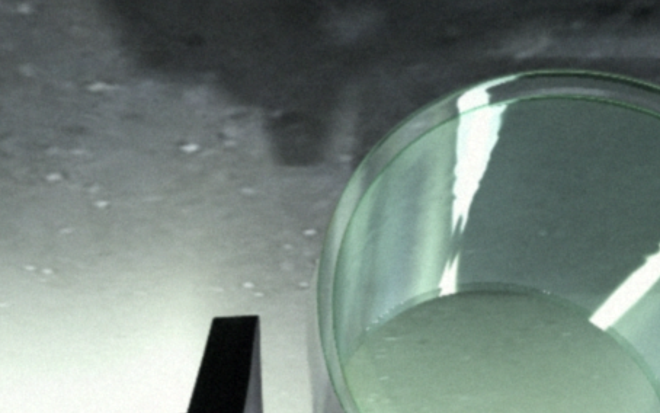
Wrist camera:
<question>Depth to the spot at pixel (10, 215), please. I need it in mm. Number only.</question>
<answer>204</answer>
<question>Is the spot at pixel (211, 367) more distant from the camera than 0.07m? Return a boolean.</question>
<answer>True</answer>
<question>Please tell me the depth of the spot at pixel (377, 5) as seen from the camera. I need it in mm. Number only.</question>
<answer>146</answer>
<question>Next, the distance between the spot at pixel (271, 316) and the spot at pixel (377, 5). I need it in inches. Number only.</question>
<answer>4.9</answer>
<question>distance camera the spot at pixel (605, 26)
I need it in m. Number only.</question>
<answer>0.151</answer>
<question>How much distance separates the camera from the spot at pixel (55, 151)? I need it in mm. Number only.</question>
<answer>182</answer>
